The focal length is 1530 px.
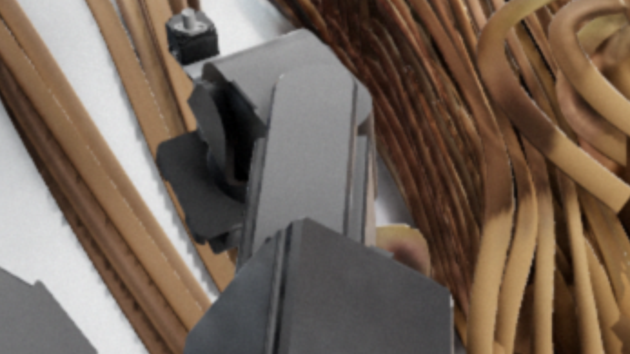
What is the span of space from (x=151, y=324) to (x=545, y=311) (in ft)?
0.85

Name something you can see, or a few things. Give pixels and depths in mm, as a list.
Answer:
- long brown strip (100, 227): 1050 mm

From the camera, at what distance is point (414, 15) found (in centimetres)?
106.6

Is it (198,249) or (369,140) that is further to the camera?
(198,249)

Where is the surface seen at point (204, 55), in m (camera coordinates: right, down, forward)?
(-0.067, -0.074, 0.926)

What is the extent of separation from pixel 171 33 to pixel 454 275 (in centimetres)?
25.4

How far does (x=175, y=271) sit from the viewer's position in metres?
1.04

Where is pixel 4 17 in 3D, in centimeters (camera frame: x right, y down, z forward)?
(-23.6, -12.1, 115.6)

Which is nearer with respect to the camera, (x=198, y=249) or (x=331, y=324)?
(x=331, y=324)

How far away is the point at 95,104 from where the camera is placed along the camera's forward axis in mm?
1120

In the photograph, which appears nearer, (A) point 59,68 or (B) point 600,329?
(B) point 600,329

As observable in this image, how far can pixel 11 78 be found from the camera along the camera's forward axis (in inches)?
44.02

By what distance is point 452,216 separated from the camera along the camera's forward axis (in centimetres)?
100.9

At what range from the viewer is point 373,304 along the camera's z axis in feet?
2.04

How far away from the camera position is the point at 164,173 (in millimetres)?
895

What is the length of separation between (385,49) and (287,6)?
0.12 m

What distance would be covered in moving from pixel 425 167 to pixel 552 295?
129mm

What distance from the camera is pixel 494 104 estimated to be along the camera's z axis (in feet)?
3.31
